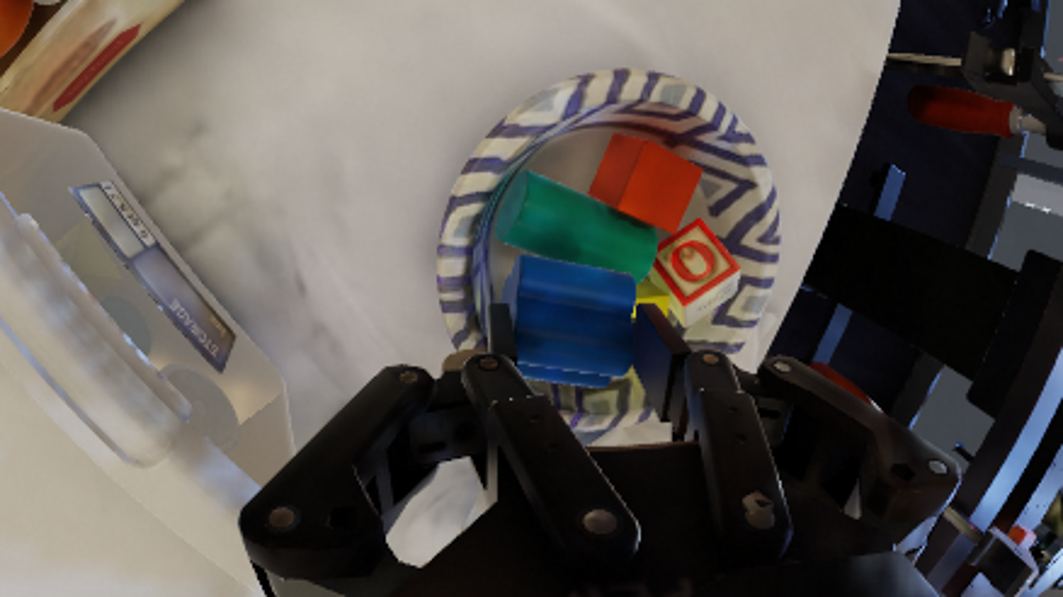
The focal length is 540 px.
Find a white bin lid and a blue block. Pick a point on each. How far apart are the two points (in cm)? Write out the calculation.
White bin lid: at (1, 476), depth ≈ 10.2 cm
Blue block: at (586, 309), depth ≈ 17.3 cm
Gap in the image plane ≈ 17.8 cm
Depth gap = 17.3 - 10.2 = 7.1 cm
Total distance = √(gap in the image plane² + depth gap²) = √(17.8² + 7.1²) = 19.2 cm
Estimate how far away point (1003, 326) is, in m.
0.208
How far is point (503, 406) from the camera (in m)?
0.098
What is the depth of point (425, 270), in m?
0.227
